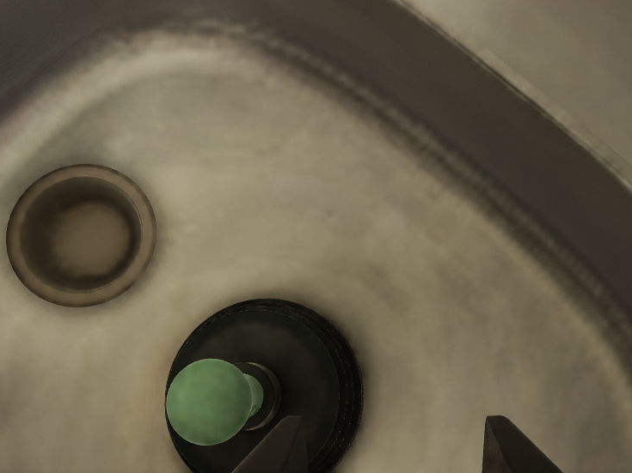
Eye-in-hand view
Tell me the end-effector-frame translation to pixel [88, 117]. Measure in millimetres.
Left: 155 mm, down: 29 mm and forward: 279 mm.

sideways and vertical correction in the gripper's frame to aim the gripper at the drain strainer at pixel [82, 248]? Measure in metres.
Left: 0.153 m and down: 0.085 m.

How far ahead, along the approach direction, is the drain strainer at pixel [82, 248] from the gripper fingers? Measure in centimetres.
24.0 cm.

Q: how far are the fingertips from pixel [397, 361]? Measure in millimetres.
250 mm.

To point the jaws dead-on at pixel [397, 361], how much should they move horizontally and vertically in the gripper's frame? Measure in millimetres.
Right: 4 mm and down: 134 mm.

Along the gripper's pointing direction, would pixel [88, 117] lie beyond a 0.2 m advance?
Yes.

